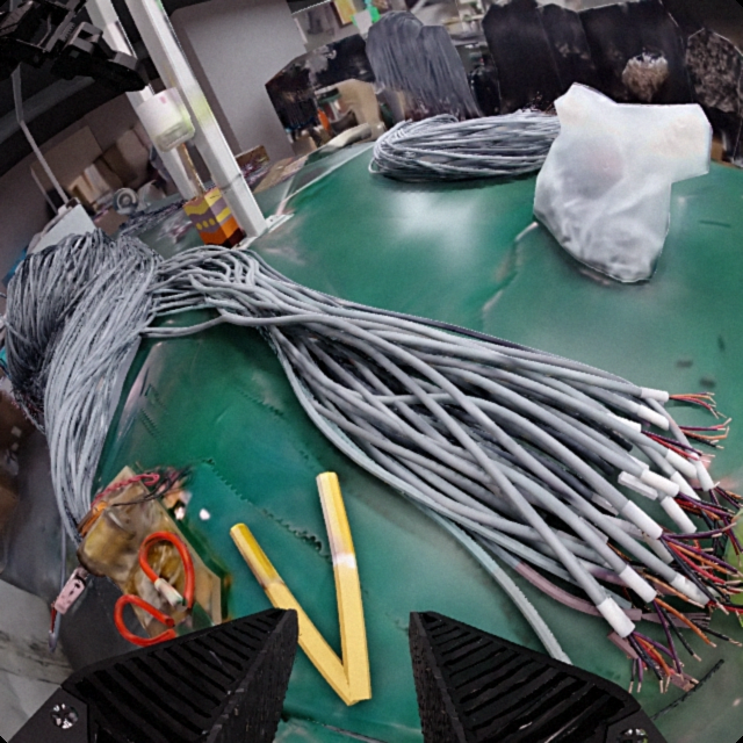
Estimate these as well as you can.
What forward distance along the tool axis separates the fingertips from the mauve cable @ x=594, y=611 (m)? Use a full sentence. The fingertips would come level with the mauve cable @ x=594, y=611 after a forward move of 0.061 m.
tool tip to the white bag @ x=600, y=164, distance please
(in m) Use a full sentence. Measured from the fingertips, the white bag is 0.413 m away.
Looking at the wrist camera feed, what's the up/down separation between the mauve cable @ x=594, y=611 and the gripper's pointing line (m)? Use a full sentence. Relative to where the jaws point in the wrist view, the mauve cable @ x=594, y=611 is 0.064 m down.
Relative to the hand, does the mauve cable @ x=594, y=611 fall on the left or right? Use a full sentence. Horizontally, the mauve cable @ x=594, y=611 is offset from the gripper to the right.
